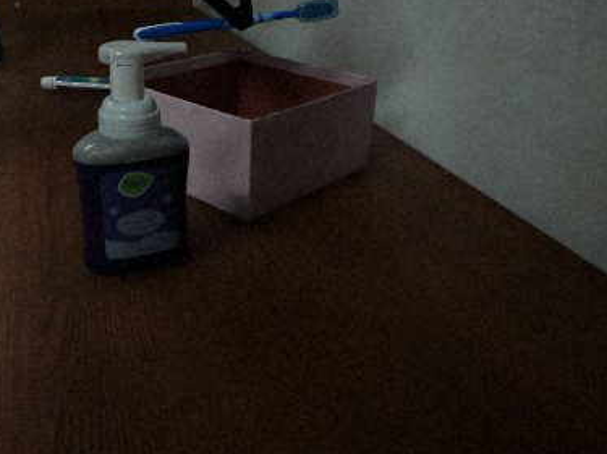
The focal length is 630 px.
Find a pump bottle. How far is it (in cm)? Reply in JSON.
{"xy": [130, 217], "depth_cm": 44.6}
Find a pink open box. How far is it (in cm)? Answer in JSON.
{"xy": [233, 97], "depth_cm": 76.2}
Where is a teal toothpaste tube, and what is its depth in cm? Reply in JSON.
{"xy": [68, 83], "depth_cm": 88.1}
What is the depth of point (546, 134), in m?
0.526
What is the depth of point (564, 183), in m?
0.515
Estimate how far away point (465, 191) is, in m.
0.614
